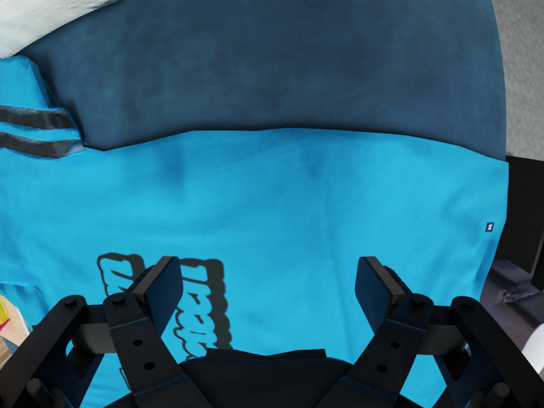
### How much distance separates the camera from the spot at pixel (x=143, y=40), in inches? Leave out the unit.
6.5

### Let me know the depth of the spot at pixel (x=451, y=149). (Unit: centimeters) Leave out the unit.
17.9

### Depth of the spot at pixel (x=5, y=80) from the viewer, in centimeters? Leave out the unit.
14.7

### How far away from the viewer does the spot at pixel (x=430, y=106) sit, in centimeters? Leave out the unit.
17.7

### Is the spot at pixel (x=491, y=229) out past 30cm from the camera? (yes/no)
No.

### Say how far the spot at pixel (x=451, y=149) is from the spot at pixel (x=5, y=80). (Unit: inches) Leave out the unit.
16.2

